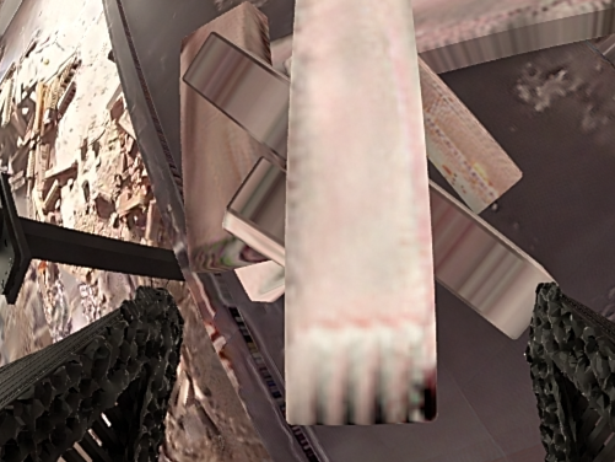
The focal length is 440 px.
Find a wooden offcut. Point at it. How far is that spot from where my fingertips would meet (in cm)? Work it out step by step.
Where the fingertips would meet: at (351, 313), depth ~ 9.6 cm
Wooden offcut: at (354, 55), depth ~ 16.4 cm
Forward = object depth - fingertip depth = 16.4 - 9.6 = 6.8 cm
Right of the fingertips ~ 0.1 cm
Down from the fingertips ~ -8.2 cm
Total distance = sqrt(forward**2 + right**2 + down**2) = sqrt(6.8**2 + 0.1**2 + (-8.2)**2) = 10.7 cm
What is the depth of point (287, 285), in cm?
14.2
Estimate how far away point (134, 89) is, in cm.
39.0
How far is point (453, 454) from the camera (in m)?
0.206
